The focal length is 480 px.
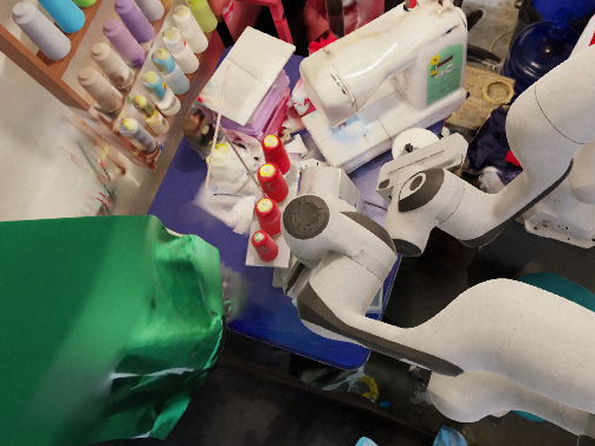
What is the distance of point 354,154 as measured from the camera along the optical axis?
1.278 m

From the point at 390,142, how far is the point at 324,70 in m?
0.299

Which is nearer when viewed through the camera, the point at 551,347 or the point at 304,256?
the point at 551,347

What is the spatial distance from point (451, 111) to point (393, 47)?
0.319 metres

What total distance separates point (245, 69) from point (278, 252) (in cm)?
49.6

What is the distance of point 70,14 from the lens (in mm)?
967

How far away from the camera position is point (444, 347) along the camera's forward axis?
1.853 feet

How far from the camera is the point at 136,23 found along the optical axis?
115.7 cm

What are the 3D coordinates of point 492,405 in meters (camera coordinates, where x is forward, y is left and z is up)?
(0.761, -0.308, -0.287)

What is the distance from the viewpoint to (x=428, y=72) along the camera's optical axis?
3.777 feet

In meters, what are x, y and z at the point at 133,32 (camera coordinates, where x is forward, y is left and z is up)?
(1.182, 0.401, 0.465)

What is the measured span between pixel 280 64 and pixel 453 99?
1.528 ft

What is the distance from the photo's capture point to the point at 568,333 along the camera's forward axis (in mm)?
488

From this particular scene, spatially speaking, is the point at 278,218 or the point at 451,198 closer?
the point at 451,198

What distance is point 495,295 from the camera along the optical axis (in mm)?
547

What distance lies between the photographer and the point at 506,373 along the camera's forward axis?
0.533 meters

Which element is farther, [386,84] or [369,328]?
[386,84]
